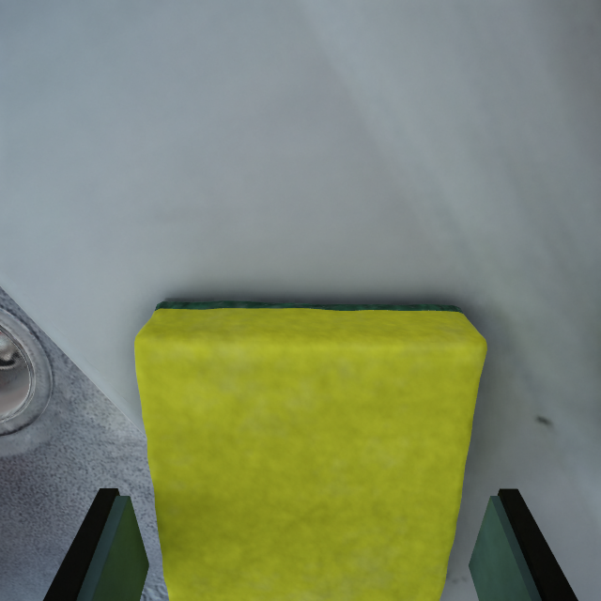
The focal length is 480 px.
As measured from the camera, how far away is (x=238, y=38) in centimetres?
9.5

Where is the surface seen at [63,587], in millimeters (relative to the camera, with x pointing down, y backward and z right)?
(55, -92, -45)

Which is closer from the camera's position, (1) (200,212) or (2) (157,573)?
(1) (200,212)

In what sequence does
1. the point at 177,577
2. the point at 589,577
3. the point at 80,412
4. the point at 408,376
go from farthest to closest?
the point at 80,412, the point at 589,577, the point at 177,577, the point at 408,376

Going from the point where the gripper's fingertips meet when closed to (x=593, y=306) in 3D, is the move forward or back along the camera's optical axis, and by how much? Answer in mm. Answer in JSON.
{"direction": "back", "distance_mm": 26}

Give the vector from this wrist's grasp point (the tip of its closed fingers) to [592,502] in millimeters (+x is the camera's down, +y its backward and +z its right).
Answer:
(3, -23, 83)

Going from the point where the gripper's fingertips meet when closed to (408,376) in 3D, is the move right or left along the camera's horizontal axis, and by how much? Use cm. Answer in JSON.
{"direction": "right", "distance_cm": 2.1}

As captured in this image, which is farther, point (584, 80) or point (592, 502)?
point (592, 502)

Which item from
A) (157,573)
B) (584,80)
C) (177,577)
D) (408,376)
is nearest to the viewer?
(584,80)

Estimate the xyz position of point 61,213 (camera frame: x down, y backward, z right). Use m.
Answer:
(-0.020, -0.108, -0.054)

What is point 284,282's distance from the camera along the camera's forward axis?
0.115 metres

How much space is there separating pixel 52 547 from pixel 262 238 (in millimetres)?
340

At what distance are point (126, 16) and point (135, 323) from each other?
67 mm

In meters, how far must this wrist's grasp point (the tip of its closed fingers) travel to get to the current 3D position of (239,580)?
0.025

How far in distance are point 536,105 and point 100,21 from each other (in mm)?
82

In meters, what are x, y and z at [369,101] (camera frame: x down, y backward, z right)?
(-0.041, -0.100, 0.014)

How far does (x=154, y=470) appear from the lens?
0.362ft

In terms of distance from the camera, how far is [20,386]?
0.331m

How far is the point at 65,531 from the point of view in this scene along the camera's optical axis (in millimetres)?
334

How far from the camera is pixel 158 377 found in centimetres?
10.1

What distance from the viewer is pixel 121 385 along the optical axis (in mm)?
126

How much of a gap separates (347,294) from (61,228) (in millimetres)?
68

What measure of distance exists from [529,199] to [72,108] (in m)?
0.092

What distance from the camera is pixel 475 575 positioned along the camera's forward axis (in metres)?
0.120

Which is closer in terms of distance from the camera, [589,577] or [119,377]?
[119,377]

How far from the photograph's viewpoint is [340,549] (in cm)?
12.1

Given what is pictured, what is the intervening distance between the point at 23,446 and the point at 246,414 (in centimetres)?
28.0
